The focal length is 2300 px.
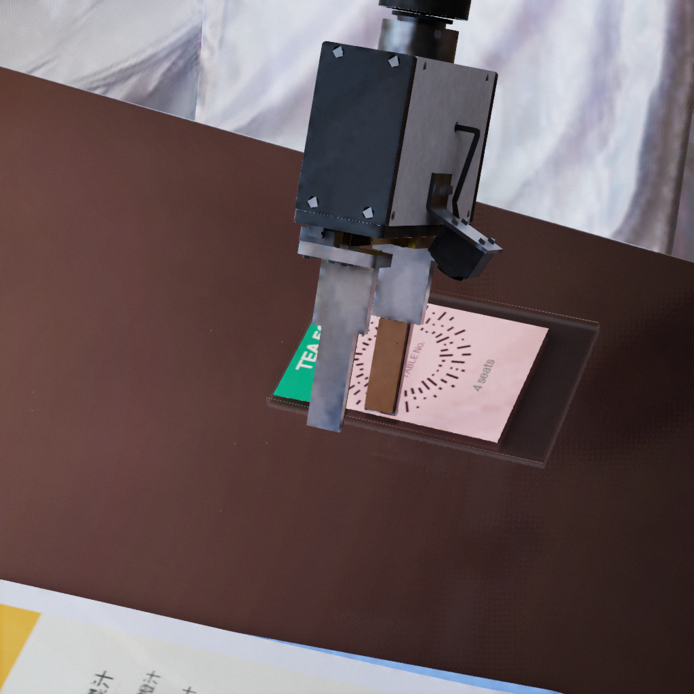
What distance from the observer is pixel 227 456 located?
45.69 inches

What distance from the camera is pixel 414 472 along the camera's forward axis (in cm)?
114.2

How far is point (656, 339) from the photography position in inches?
47.02

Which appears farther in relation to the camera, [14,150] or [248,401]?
[14,150]

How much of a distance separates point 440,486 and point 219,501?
0.110m

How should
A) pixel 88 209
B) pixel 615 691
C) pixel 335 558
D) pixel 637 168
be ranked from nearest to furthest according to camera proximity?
1. pixel 615 691
2. pixel 335 558
3. pixel 88 209
4. pixel 637 168

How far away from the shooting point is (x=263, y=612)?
108.6 centimetres

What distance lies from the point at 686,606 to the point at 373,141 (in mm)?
260

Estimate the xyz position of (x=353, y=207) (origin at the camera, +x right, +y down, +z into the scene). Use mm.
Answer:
(3, -62, 1031)

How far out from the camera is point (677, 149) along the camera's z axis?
1.642 meters

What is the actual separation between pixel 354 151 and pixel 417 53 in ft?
0.236

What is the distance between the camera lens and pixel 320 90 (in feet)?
3.388

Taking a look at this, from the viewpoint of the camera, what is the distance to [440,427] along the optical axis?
3.796ft

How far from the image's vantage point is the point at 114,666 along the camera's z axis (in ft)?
3.490

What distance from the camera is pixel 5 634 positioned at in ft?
3.553

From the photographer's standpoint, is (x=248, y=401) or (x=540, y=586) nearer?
(x=540, y=586)

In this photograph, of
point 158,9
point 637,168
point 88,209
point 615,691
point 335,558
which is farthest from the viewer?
point 158,9

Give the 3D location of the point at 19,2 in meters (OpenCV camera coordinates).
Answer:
(-0.274, -0.289, 1.928)

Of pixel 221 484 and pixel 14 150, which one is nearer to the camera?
pixel 221 484

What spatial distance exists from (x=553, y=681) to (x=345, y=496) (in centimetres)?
15.3

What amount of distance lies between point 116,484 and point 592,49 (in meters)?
0.612

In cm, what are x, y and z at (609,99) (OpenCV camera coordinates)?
(18.6, -17.5, 162.7)
